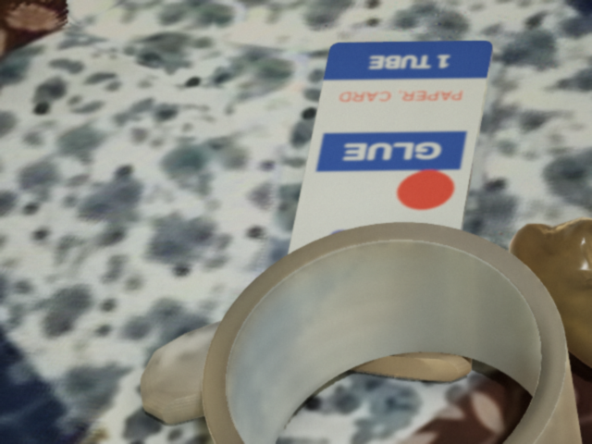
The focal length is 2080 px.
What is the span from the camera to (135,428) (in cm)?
55.6

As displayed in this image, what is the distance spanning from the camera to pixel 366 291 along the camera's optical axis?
0.527 m

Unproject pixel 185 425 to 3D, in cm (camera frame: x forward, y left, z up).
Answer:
(55.5, 3.0, -5.4)

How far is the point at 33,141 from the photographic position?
2.065 ft

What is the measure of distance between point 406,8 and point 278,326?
165mm

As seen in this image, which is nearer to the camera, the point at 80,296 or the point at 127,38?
the point at 80,296

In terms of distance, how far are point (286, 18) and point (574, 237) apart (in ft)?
0.521

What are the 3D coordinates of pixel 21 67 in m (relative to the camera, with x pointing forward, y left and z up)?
(0.651, 0.086, 0.048)

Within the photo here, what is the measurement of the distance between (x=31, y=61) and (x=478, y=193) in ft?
0.498

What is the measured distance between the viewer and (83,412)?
56.2 cm

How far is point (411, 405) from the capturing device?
55.2 centimetres

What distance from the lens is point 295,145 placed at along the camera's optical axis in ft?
2.025

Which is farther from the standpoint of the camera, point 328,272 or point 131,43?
point 131,43

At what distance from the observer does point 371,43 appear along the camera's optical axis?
2.084 feet

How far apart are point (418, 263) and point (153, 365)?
0.083 m

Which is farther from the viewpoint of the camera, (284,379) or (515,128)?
(515,128)

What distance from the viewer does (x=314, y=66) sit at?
638 millimetres
